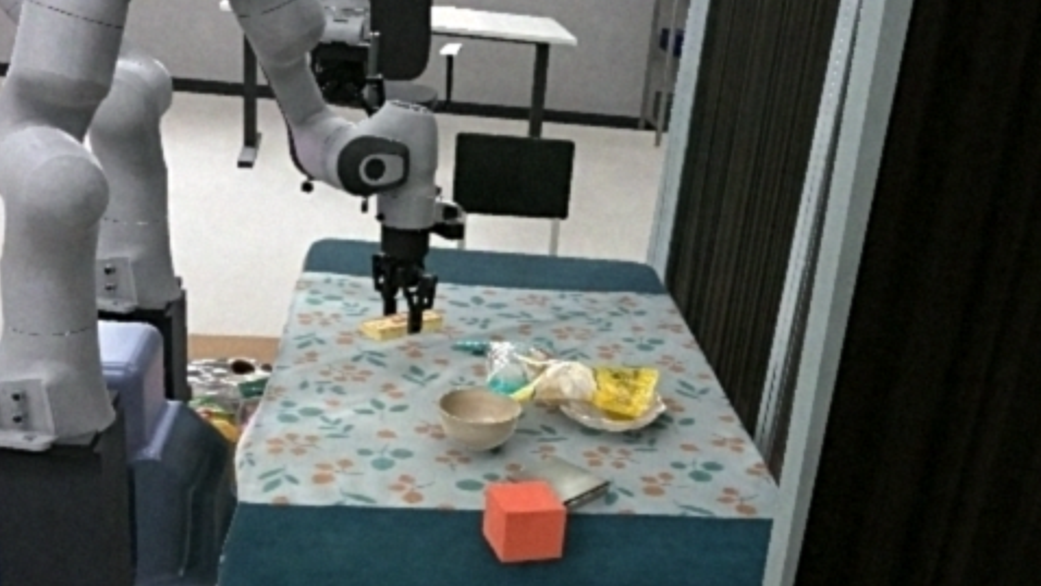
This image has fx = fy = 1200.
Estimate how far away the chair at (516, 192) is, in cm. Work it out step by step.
Real size ≈ 30.5 cm
Edges: (453, 188), (570, 197)
Size in pixels = √((570 − 453)² + (197 − 188)²) = 117 px
Depth = focal length × real size ÷ size in pixels = 1200 × 30.5 ÷ 117 = 312.8 cm
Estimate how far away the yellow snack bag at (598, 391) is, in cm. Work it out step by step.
Real size ≈ 18.7 cm
Edges: (529, 384), (652, 397)
Size in pixels = √((652 − 529)² + (397 − 384)²) = 124 px
Depth = focal length × real size ÷ size in pixels = 1200 × 18.7 ÷ 124 = 181.0 cm
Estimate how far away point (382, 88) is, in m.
1.960
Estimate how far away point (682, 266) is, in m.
2.691
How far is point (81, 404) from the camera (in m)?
1.543
